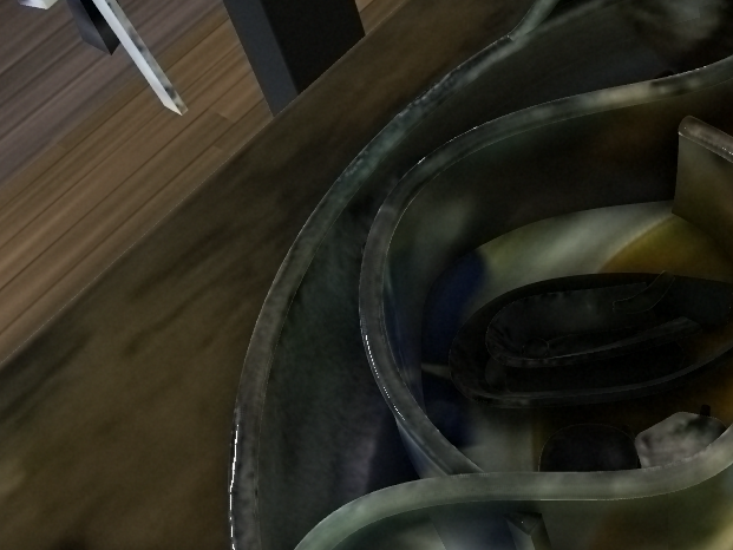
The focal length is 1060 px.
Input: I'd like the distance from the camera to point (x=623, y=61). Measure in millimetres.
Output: 296 mm
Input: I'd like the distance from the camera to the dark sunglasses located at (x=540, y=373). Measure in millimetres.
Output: 250 mm
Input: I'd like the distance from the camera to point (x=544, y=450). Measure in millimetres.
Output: 239 mm
